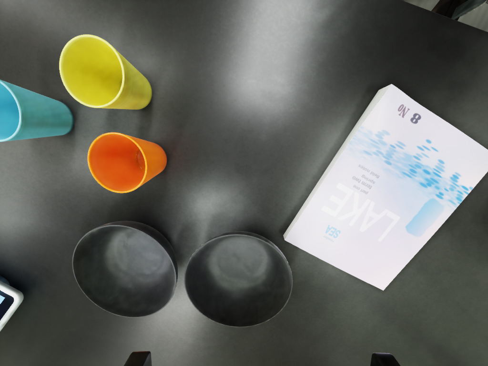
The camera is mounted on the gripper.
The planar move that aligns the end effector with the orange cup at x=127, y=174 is 18.8 cm to the left and 5.1 cm up.
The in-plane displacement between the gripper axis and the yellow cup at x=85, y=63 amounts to 21.0 cm to the left and 19.8 cm up.
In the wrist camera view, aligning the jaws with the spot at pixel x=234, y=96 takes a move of 2.1 cm to the left and 17.2 cm up.
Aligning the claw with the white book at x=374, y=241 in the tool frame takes 21.3 cm to the right and 6.4 cm down.
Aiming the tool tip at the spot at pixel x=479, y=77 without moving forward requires 33.8 cm to the right and 19.2 cm up.
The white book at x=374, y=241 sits 31.4 cm from the gripper's fingertips.
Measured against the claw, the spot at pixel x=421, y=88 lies right.
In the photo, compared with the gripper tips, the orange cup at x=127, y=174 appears higher.
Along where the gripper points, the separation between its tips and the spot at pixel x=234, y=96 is 23.9 cm.
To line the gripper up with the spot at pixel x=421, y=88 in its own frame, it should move 26.0 cm to the right and 17.9 cm up.
